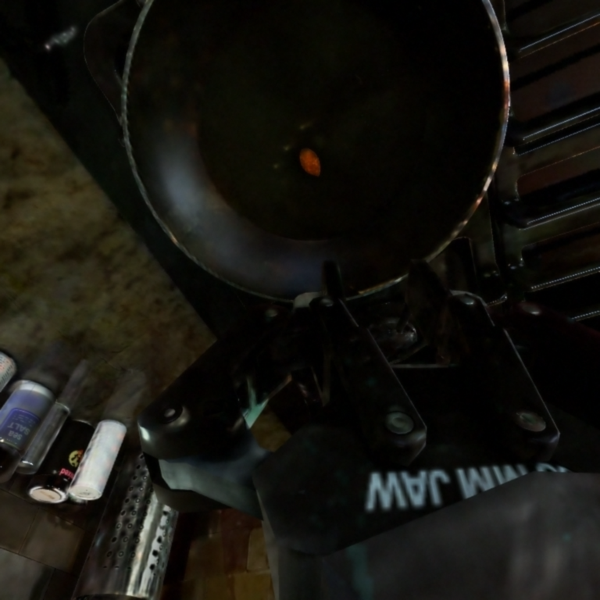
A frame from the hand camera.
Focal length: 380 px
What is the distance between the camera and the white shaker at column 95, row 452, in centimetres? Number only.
47.4
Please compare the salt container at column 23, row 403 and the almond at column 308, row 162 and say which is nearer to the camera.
almond
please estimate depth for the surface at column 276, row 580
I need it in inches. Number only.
2.6
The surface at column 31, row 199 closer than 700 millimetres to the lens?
Yes
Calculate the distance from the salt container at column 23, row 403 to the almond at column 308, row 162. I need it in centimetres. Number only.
44.0
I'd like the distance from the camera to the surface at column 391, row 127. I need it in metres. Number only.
0.231
